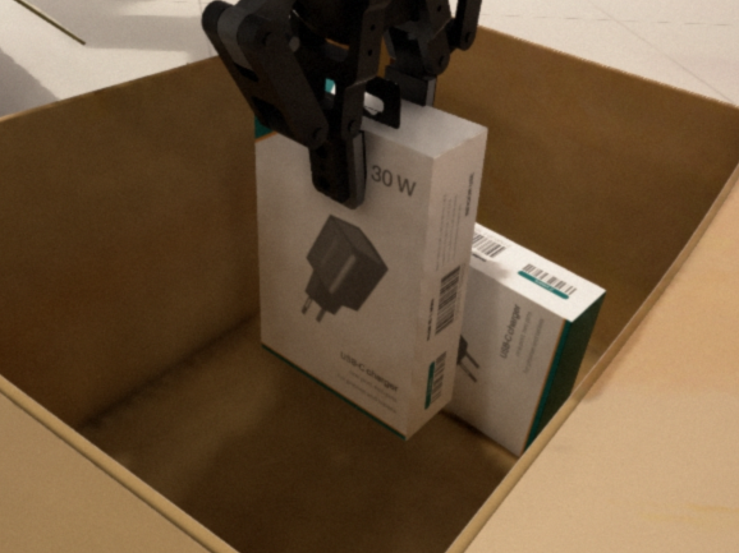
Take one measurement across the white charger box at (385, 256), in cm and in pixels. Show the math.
True size ≈ 10.4 cm
Edge pixels: (258, 240), (469, 268)
Apparent size = √((469 - 258)² + (268 - 240)²) = 213 px
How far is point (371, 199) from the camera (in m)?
0.325
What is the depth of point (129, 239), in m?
0.384
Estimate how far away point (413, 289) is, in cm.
32.9
